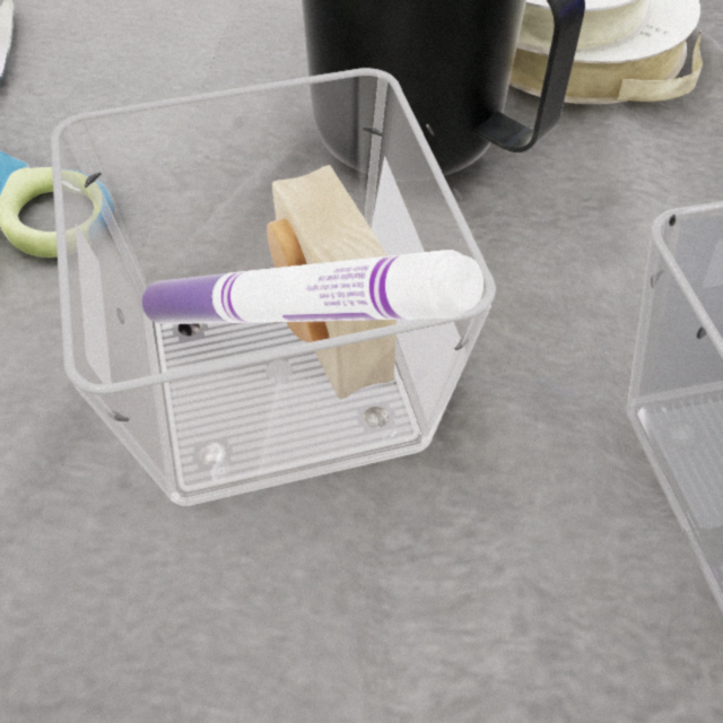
which of the point at 637,712 and the point at 542,20 does the camera see from farther away
Answer:
The point at 542,20
which of the point at 99,515 and the point at 105,19 does the camera see from farther away
Answer:
The point at 105,19
which of the point at 524,609 and the point at 7,298 does the camera see from farther away
Answer:
The point at 7,298
Let me know the depth of the point at 268,504. No need to be exact.
Answer:
25 centimetres
